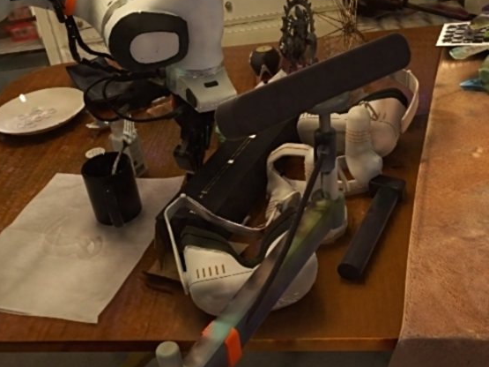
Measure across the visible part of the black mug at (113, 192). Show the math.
Real span: about 12.5 cm
Edge pixels: (101, 153), (124, 223)
Apparent span = sqrt((124 - 101)^2 + (223 - 153)^2) = 74 px
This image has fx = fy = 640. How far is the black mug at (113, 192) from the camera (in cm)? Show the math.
Distance from the camera = focal length * real span / apparent span = 640 * 12.5 / 74 = 108.1 cm
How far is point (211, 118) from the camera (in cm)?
101.2
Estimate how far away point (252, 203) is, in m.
1.037
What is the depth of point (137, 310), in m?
0.886
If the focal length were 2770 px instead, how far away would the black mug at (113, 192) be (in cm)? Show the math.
Distance from the camera = focal length * real span / apparent span = 2770 * 12.5 / 74 = 467.9 cm
